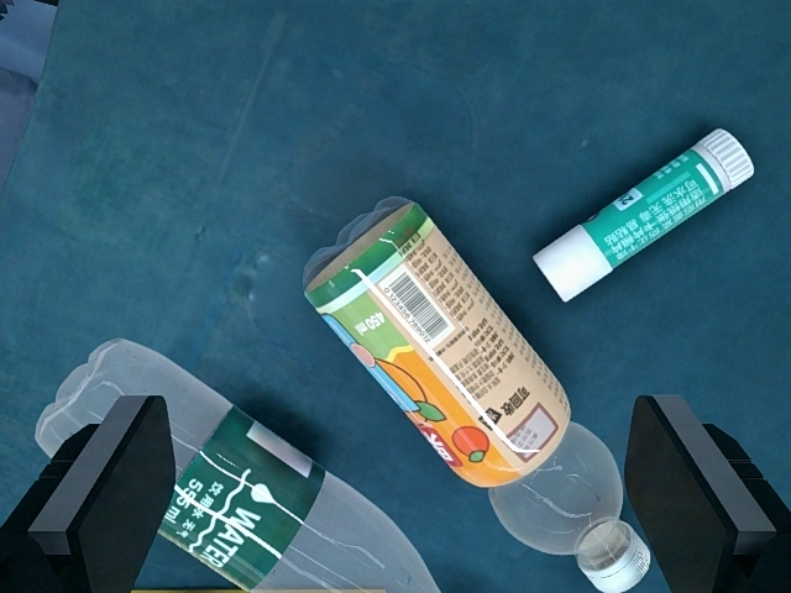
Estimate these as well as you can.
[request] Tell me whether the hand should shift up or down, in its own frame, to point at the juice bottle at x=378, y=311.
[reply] down
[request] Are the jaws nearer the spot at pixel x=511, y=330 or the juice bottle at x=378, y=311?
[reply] juice bottle at x=378, y=311
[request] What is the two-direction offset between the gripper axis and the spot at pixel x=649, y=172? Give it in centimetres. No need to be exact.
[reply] right by 11, up by 0
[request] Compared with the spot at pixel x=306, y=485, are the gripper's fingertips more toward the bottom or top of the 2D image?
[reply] top
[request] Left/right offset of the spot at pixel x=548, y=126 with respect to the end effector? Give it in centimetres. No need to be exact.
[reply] right by 7
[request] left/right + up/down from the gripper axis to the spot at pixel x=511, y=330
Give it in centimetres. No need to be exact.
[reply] right by 5, down by 5
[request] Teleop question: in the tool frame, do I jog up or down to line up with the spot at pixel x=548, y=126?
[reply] up
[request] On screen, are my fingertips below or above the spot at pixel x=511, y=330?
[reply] below
